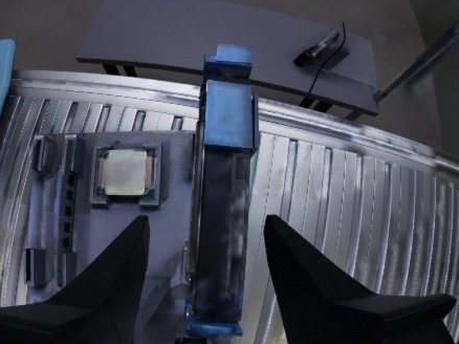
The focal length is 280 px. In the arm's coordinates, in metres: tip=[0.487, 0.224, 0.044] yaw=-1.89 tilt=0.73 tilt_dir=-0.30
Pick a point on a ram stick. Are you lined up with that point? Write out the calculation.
Ram stick: at (66, 184)
Where the gripper would land if it went straight down: (202, 229)
Error right in the picture ≈ -0.122 m
Error up in the picture ≈ 0.039 m
Picture right, in the arm's axes = (cos(yaw), sin(yaw)) = (cos(-1.89), sin(-1.89)) = (-0.314, -0.949)
Picture up, in the arm's axes = (-sin(yaw), cos(yaw)) = (0.949, -0.314)
Move = error right * picture right + error up * picture up = -0.122 * (-0.314, -0.949) + 0.039 * (0.949, -0.314) = (0.075, 0.104) m
New position = tip + move = (0.487, 0.224) + (0.075, 0.104) = (0.562, 0.328) m
Distance to move = sqrt(0.075^2 + 0.104^2) = 0.128 m
Lined up (within 0.02 m)? 0.128 >= 0.02, so no
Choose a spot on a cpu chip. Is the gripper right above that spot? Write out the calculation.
Cpu chip: at (111, 171)
Where the gripper would land if it went straight down: (202, 229)
Error right in the picture ≈ -0.082 m
Error up in the picture ≈ 0.052 m
Picture right, in the arm's axes = (cos(yaw), sin(yaw)) = (cos(-1.89), sin(-1.89)) = (-0.314, -0.949)
Picture up, in the arm's axes = (-sin(yaw), cos(yaw)) = (0.949, -0.314)
Move = error right * picture right + error up * picture up = -0.082 * (-0.314, -0.949) + 0.052 * (0.949, -0.314) = (0.075, 0.061) m
New position = tip + move = (0.487, 0.224) + (0.075, 0.061) = (0.562, 0.285) m
Distance to move = sqrt(0.075^2 + 0.061^2) = 0.097 m
Lined up (within 0.02 m)? 0.097 >= 0.02, so no
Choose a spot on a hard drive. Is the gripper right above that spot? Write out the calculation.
Hard drive: at (234, 152)
Where the gripper would land if it went straight down: (202, 229)
Error right in the picture ≈ 0.010 m
Error up in the picture ≈ 0.027 m
Picture right, in the arm's axes = (cos(yaw), sin(yaw)) = (cos(-1.89), sin(-1.89)) = (-0.314, -0.949)
Picture up, in the arm's axes = (-sin(yaw), cos(yaw)) = (0.949, -0.314)
Move = error right * picture right + error up * picture up = 0.010 * (-0.314, -0.949) + 0.027 * (0.949, -0.314) = (0.022, -0.018) m
New position = tip + move = (0.487, 0.224) + (0.022, -0.018) = (0.509, 0.206) m
Distance to move = sqrt(0.022^2 + (-0.018)^2) = 0.028 m
Lined up (within 0.02 m)? 0.028 >= 0.02, so no
